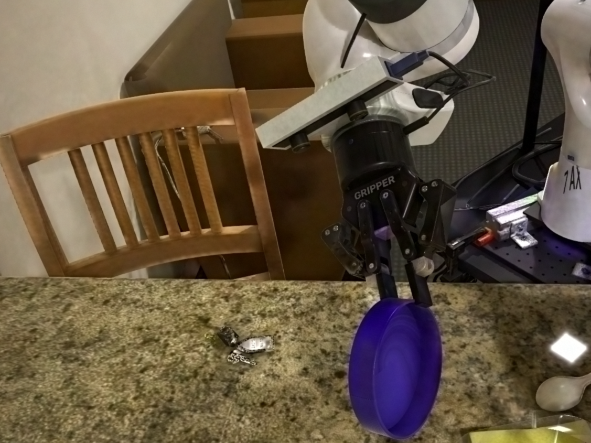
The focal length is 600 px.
The z-distance from the camera to the white spoon at pixel x=550, y=397 is 61 cm.
The z-distance from the camera to the spot at pixel x=213, y=38 is 218 cm.
The z-distance from the camera to the wooden chair at pixel x=16, y=170 is 113 cm.
The z-distance from the camera to the spot at pixel x=146, y=429 is 66 cm.
The z-distance from the camera to the spot at pixel x=139, y=374 is 72 cm.
The z-distance from the camera to the spot at pixel x=14, y=143 is 111 cm.
As for the spot at pixel x=313, y=146 and the spot at pixel x=584, y=103, the farther away is the spot at pixel x=313, y=146.
